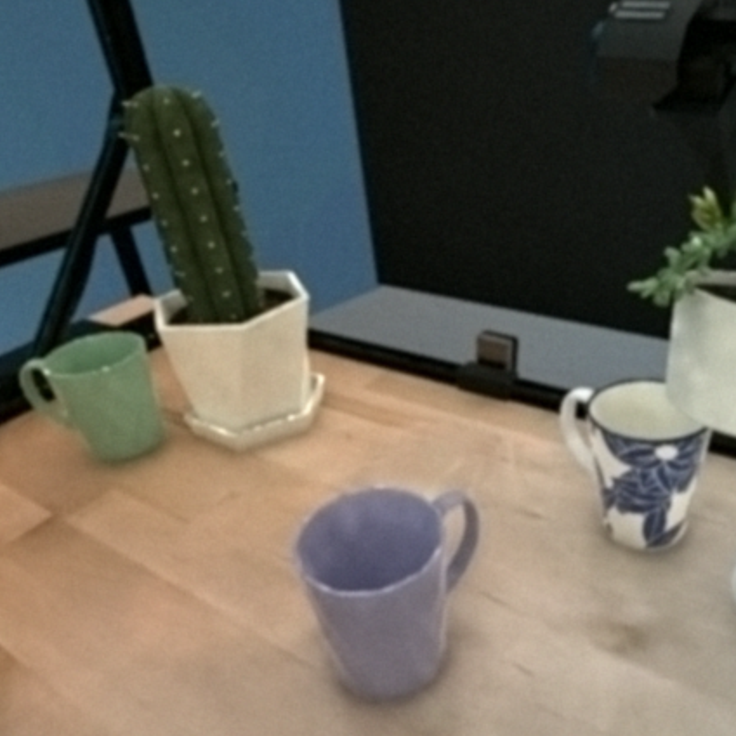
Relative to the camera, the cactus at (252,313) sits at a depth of 24.2 in.
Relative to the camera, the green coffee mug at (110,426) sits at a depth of 24.5 in.
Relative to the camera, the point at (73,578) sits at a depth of 20.3 in.
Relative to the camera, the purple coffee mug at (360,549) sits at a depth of 16.2 in.
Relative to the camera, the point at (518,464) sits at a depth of 21.8 in.
